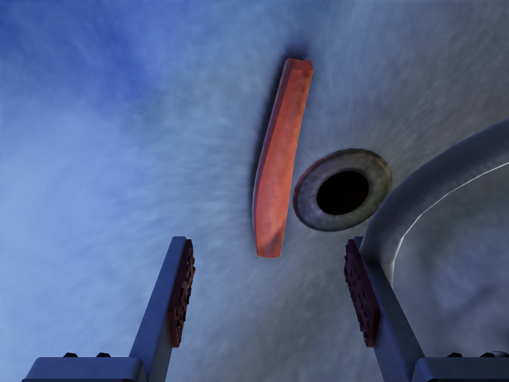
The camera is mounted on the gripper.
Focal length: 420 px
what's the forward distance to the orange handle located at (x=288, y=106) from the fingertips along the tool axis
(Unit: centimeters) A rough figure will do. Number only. 6
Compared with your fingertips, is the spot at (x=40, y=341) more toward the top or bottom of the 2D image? bottom
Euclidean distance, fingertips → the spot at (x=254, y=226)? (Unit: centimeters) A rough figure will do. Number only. 8
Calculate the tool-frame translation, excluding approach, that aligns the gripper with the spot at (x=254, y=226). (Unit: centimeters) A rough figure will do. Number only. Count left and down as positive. 1, 3
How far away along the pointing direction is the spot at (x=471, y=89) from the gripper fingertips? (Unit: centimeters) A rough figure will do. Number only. 8
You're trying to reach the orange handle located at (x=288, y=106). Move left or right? right
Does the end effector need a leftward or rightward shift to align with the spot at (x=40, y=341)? left
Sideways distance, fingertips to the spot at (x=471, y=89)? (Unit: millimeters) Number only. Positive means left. -109
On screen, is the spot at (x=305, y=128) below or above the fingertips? above
